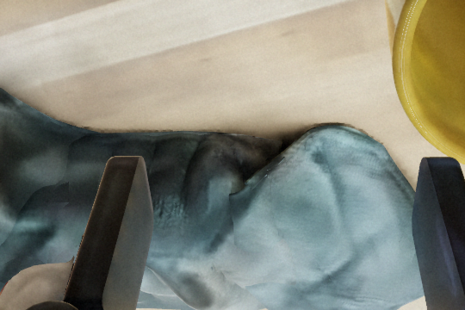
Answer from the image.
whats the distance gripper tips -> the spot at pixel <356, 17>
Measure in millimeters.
133
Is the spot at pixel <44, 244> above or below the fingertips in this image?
below
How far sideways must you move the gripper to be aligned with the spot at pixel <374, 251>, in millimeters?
47 right
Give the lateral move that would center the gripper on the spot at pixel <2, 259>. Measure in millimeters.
117 left
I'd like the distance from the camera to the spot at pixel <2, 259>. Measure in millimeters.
277
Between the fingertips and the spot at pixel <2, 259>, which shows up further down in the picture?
the spot at pixel <2, 259>
